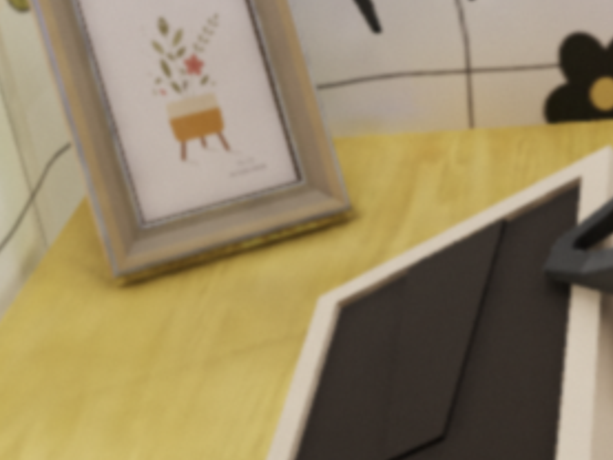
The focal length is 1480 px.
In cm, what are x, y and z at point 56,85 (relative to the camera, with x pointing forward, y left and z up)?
(84.8, 13.7, 8.0)

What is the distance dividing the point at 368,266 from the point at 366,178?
11.6 centimetres

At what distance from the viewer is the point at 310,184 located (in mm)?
883

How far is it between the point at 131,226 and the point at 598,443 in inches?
18.68

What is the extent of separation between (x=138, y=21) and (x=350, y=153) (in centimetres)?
17.6

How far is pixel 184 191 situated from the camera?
0.868m

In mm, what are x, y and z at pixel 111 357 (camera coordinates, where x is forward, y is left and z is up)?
(784, 99, -66)

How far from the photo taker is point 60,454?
2.335 feet

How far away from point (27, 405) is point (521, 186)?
32.0 cm

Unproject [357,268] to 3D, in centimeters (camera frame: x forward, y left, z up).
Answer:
(83.0, -2.8, -2.2)

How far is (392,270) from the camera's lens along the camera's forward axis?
1.956 feet

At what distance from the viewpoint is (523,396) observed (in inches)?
18.40

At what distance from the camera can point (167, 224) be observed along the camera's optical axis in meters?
0.862

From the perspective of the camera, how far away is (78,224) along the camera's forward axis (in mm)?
932

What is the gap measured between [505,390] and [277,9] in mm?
448

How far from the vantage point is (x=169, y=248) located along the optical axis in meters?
0.857

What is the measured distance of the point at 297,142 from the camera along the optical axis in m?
0.882

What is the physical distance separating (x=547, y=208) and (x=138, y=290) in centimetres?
34.5
